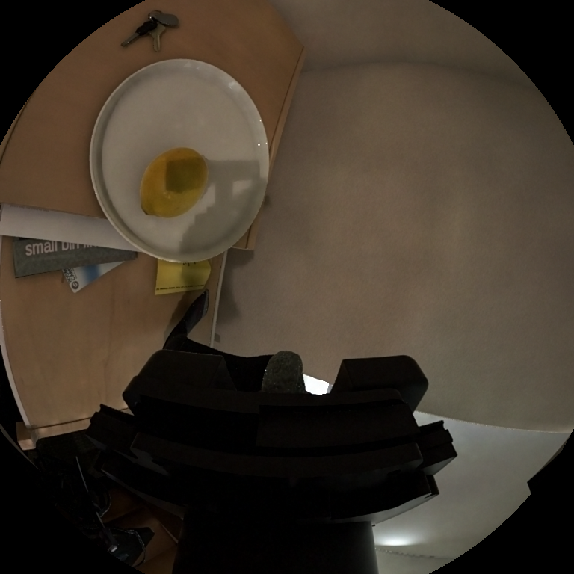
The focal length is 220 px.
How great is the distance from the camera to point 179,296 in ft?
0.99

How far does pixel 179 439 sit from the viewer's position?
0.03 m

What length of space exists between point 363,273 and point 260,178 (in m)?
0.24

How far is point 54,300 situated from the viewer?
5.57 inches

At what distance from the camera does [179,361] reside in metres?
0.04

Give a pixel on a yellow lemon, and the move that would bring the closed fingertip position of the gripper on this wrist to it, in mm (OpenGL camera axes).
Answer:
[185, 184], offset (-85, 165, -15)

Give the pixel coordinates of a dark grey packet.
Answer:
(40, 256)

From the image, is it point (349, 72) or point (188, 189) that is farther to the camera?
point (349, 72)

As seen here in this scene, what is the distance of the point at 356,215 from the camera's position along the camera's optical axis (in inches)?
15.00

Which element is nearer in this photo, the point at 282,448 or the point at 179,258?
the point at 282,448

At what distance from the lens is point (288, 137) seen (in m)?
0.46

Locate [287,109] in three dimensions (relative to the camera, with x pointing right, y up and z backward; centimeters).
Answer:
(0.1, 35.1, -33.7)

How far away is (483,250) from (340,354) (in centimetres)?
32.6

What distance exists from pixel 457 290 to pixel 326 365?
276 mm

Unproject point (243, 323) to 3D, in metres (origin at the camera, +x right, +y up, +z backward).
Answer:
(-0.102, -0.086, -0.503)

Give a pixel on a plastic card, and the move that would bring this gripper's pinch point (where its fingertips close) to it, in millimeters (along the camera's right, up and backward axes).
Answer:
(74,279), offset (-229, 85, -12)

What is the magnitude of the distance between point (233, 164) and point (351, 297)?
0.29 m

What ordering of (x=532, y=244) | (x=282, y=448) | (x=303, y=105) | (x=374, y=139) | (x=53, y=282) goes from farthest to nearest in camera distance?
(x=303, y=105)
(x=374, y=139)
(x=532, y=244)
(x=53, y=282)
(x=282, y=448)

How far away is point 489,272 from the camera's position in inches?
10.25

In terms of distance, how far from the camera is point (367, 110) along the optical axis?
360mm
